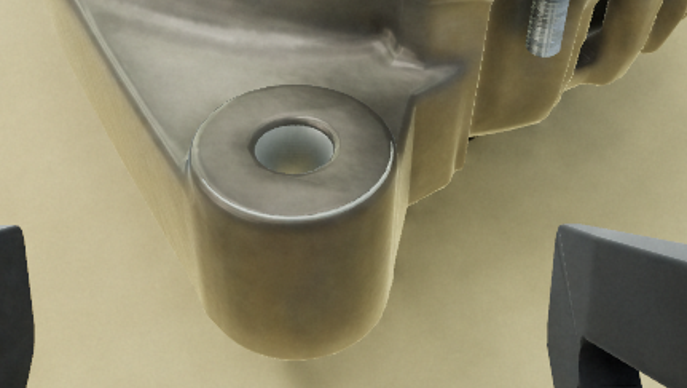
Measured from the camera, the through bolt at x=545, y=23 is 6.2 inches away.
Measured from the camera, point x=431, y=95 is 6.1 inches away.
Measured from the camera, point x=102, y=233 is 8.4 inches away.
